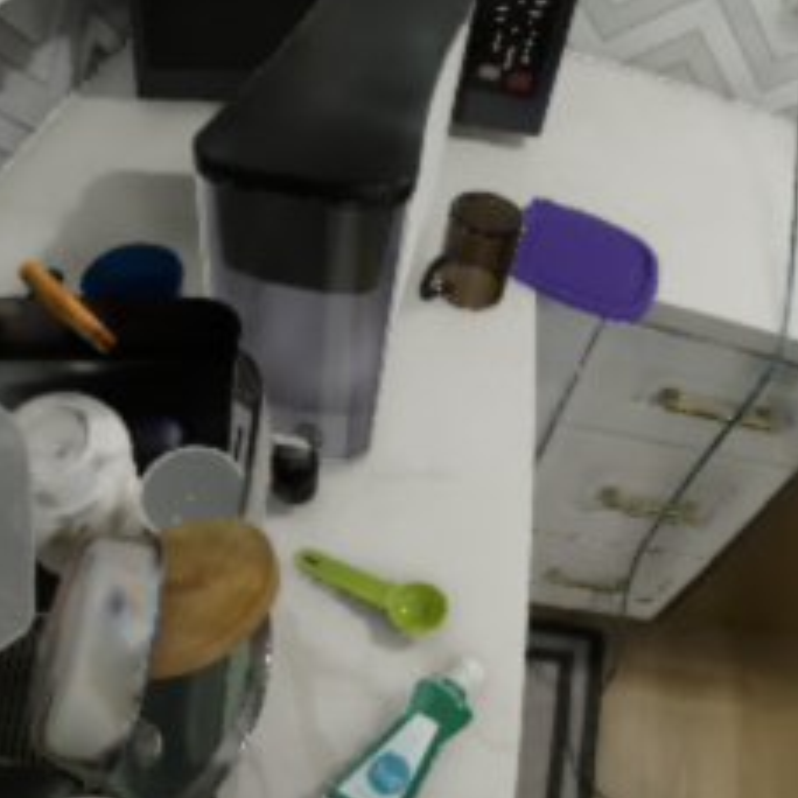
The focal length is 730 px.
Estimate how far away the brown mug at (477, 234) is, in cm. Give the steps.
Real size ≈ 11.4 cm
Endpoints: (455, 307), (491, 192)
Size in the image = √((491 - 455)² + (307 - 192)²) = 121 px
Distance from the camera = focal length · real size / size in the image = 730 · 11.4 / 121 = 68.8 cm
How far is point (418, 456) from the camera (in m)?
0.576
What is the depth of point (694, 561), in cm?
119.8
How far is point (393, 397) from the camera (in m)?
0.606
